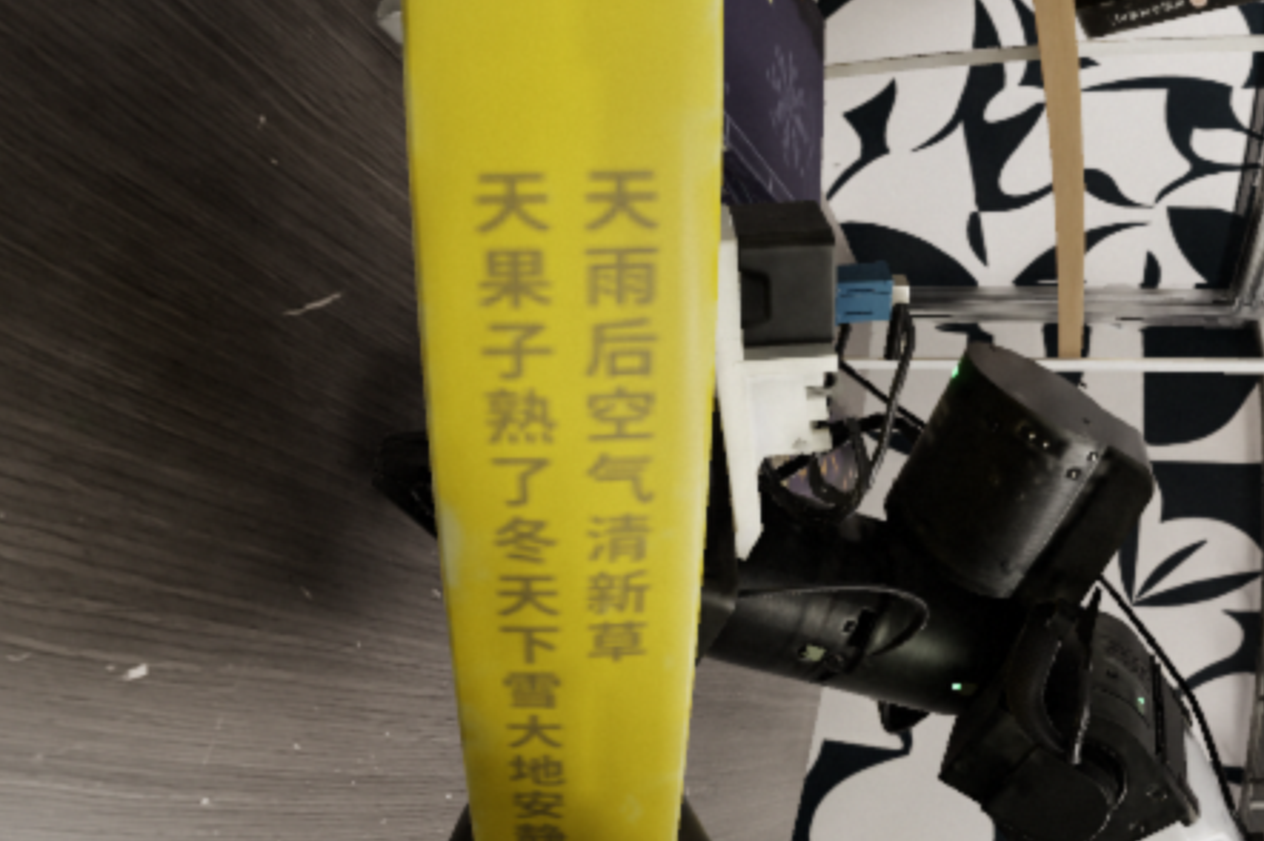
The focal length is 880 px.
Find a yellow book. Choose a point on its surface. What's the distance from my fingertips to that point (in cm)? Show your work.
Where the fingertips would meet: at (571, 824), depth ≈ 9.5 cm
Yellow book: at (610, 235), depth ≈ 3.4 cm
Forward = object depth - fingertip depth = 3.4 - 9.5 = -6.1 cm
Right of the fingertips ≈ 0.0 cm
Down from the fingertips ≈ -5.9 cm
Total distance = sqrt(forward^2 + right^2 + down^2) = sqrt((-6.1)^2 + 0.0^2 + (-5.9)^2) = 8.5 cm
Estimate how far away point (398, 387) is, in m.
0.287
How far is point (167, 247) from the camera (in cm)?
21.0
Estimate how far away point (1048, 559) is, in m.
0.227
